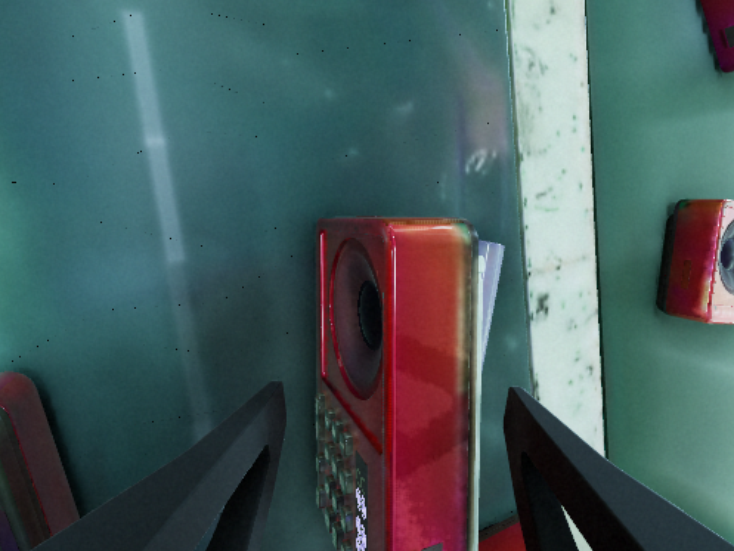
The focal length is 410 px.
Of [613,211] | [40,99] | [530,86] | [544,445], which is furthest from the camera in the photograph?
[613,211]

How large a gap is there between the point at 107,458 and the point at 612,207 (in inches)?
10.17

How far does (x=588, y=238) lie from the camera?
0.696ft

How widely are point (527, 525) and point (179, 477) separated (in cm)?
7.2

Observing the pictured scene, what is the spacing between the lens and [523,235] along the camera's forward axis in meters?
0.197

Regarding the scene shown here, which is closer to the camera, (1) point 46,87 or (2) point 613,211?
(1) point 46,87

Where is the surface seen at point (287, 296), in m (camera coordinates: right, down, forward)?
(-0.030, 0.007, 0.160)

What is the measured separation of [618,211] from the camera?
22.8 cm

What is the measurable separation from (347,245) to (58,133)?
93 millimetres

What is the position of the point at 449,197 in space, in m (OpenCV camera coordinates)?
(0.037, -0.035, 0.180)

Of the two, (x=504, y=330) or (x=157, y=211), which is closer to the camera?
(x=157, y=211)

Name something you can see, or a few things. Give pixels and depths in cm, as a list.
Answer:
- radio (427, 542): 10.9 cm

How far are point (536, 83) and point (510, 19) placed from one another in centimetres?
3.1

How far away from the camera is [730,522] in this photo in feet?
1.033

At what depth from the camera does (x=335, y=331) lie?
0.476 ft

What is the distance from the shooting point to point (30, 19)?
120 mm

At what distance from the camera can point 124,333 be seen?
0.141m

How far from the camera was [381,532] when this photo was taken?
4.30 inches
